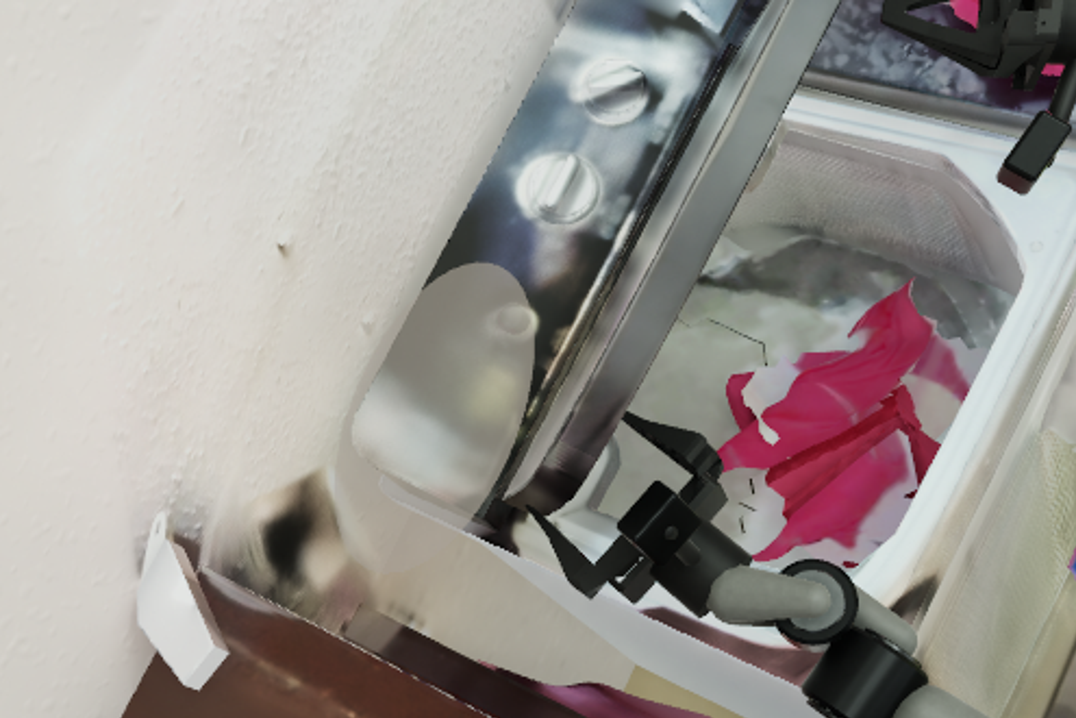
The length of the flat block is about 10.0 centimeters.
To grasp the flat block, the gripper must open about 5.1 centimeters.
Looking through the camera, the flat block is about 105.8 centimeters away.
